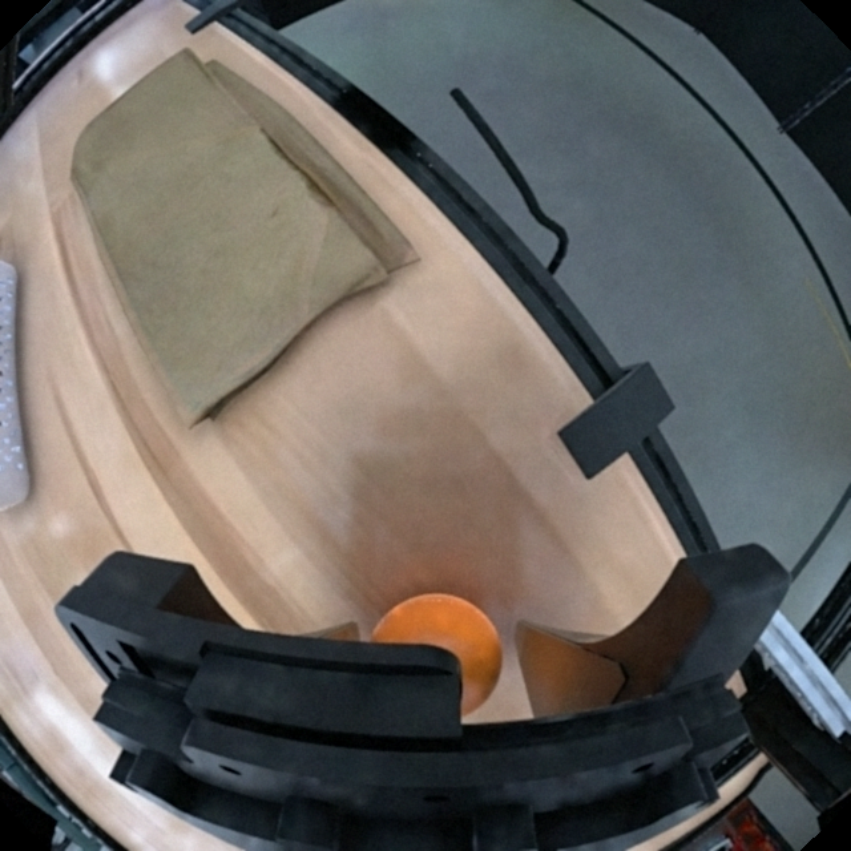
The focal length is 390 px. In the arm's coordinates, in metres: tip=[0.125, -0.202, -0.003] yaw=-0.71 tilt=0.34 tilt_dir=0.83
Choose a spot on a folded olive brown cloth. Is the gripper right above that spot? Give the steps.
Folded olive brown cloth: pixel (236, 181)
Going straight down, the gripper lands at: (436, 616)
Error right in the picture ≈ -0.092 m
Error up in the picture ≈ 0.203 m
Picture right, in the arm's axes = (cos(yaw), sin(yaw)) = (cos(-0.71), sin(-0.71)) = (0.758, -0.652)
Picture up, in the arm's axes = (-sin(yaw), cos(yaw)) = (0.652, 0.758)
Move = error right × picture right + error up × picture up = -0.092 × (0.758, -0.652) + 0.203 × (0.652, 0.758) = (0.063, 0.214) m
Goal = tip + move = (0.125, -0.202) + (0.063, 0.214) = (0.188, 0.012) m
Distance to move = √(0.063² + 0.214²) = 0.223 m
Lined up (within 0.02 m)? 0.223 ≥ 0.02, so no
